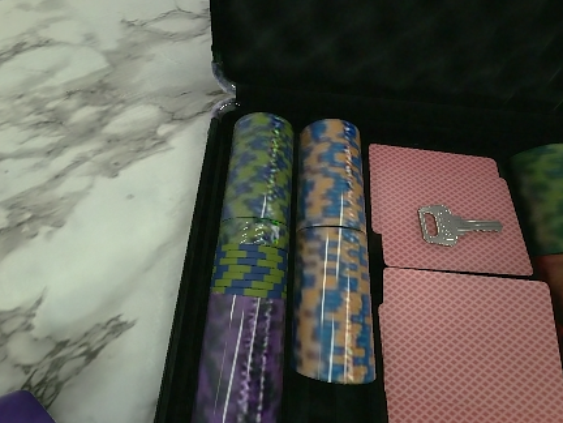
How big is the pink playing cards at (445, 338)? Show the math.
Real span: about 8.9 cm
Edge pixels: (383, 333), (559, 349)
Apparent span = sqrt((559 - 383)^2 + (349 - 333)^2) = 177 px
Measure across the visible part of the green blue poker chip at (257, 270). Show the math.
Real span: about 3.6 cm
Edge pixels: (213, 267), (286, 273)
Apparent span = sqrt((286 - 213)^2 + (273 - 267)^2) = 73 px
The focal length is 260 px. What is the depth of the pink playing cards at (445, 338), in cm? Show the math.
Distance from the camera = focal length * real span / apparent span = 260 * 8.9 / 177 = 13.1 cm
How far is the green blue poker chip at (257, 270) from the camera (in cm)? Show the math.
Distance from the camera = focal length * real span / apparent span = 260 * 3.6 / 73 = 12.8 cm
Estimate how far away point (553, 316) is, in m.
0.138
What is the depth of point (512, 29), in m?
0.148
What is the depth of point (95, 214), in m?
0.177
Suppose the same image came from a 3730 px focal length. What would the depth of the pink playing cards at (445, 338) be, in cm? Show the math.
Distance from the camera = focal length * real span / apparent span = 3730 * 8.9 / 177 = 187.6 cm
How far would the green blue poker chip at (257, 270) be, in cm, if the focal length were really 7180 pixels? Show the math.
Distance from the camera = focal length * real span / apparent span = 7180 * 3.6 / 73 = 354.1 cm
